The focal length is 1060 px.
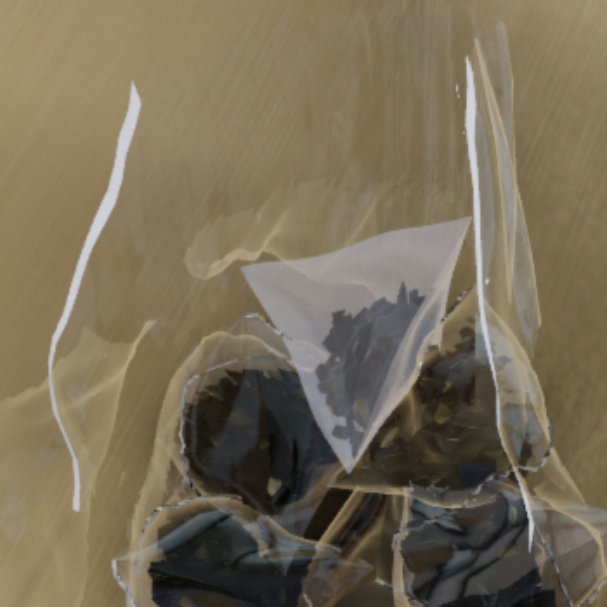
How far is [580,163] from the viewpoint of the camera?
27.8cm

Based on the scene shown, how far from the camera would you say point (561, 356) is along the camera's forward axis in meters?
0.256

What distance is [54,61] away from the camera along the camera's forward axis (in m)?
0.296

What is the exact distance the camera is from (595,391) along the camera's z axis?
0.252 metres

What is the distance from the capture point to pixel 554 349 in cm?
25.7

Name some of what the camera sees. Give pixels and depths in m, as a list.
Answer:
- clear bag (297, 174): 0.221 m

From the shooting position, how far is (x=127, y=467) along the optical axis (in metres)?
0.249

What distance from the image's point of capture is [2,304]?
267 mm

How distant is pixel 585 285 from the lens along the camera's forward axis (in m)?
0.264
